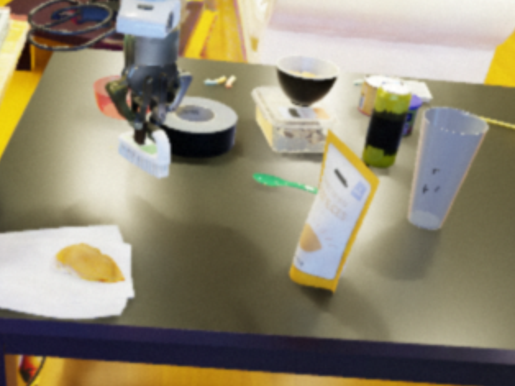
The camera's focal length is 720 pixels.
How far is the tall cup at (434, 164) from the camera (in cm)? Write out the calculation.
True span ≈ 18.3 cm
Edge pixels: (408, 219), (460, 110)
Span in pixels = √((460 − 408)² + (219 − 110)²) = 121 px
Depth = focal length × true span ÷ span in pixels = 720 × 18.3 ÷ 121 = 108.9 cm
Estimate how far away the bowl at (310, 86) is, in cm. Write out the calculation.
True span ≈ 10.0 cm
Edge pixels: (279, 81), (335, 81)
Span in pixels = 335 − 279 = 56 px
Depth = focal length × true span ÷ span in pixels = 720 × 10.0 ÷ 56 = 128.6 cm
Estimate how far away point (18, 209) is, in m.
1.07
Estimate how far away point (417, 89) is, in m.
1.60
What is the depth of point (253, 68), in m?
1.66
